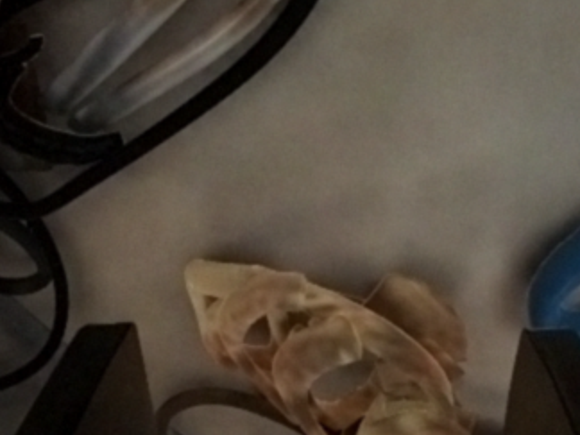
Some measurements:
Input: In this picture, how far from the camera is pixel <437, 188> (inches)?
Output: 3.6
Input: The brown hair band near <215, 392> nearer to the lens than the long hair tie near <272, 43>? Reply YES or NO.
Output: NO
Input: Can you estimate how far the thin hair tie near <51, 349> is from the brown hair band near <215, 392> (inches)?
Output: 1.6
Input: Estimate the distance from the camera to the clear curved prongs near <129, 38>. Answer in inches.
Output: 3.2
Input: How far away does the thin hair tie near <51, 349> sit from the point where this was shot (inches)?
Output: 4.9
